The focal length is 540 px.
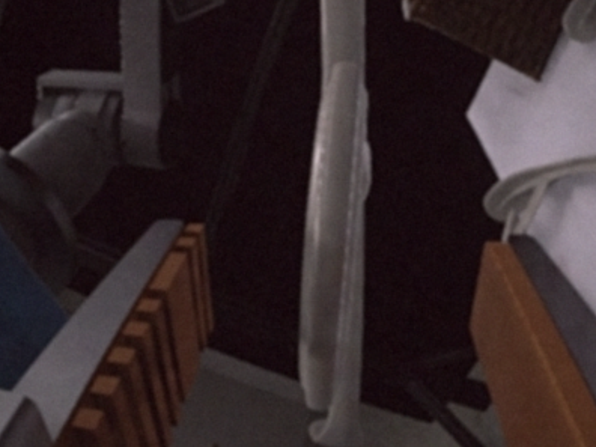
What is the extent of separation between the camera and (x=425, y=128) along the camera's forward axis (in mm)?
1432

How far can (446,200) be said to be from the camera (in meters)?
1.490

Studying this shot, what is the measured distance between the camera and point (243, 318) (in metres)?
1.466

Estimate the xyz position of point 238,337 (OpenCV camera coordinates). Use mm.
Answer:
(-209, 395, 1821)

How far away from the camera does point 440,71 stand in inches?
54.00

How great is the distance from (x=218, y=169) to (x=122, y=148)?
0.981 m

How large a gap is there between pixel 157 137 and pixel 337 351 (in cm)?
52.5

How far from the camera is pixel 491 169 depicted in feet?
4.745

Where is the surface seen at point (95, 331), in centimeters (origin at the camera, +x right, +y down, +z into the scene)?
(-1.9, 1.0, 4.8)

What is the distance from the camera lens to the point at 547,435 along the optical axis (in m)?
0.041

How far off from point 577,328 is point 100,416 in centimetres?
4.4

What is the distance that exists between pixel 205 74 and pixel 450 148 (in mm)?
718

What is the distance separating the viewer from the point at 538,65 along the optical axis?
0.420 meters

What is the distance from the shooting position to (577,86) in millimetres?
351

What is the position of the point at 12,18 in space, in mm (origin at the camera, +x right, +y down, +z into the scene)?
(-910, -636, 1444)

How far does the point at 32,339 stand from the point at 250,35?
3.981ft

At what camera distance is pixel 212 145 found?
1.540 metres
